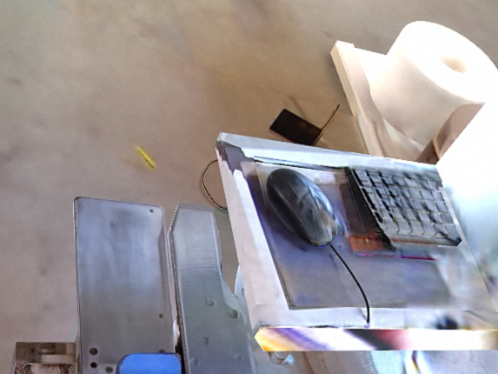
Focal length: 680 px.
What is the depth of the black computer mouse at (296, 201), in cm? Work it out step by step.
Real size ~ 10.6 cm
Opposite edges: (269, 174), (334, 239)
Size in pixels = sqrt((334 - 269)**2 + (239 - 174)**2) = 92 px
Distance from the camera = focal length * real size / size in pixels = 680 * 10.6 / 92 = 78.3 cm
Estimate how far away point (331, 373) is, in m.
1.093
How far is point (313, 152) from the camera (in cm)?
84.4
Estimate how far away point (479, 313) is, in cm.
79.7
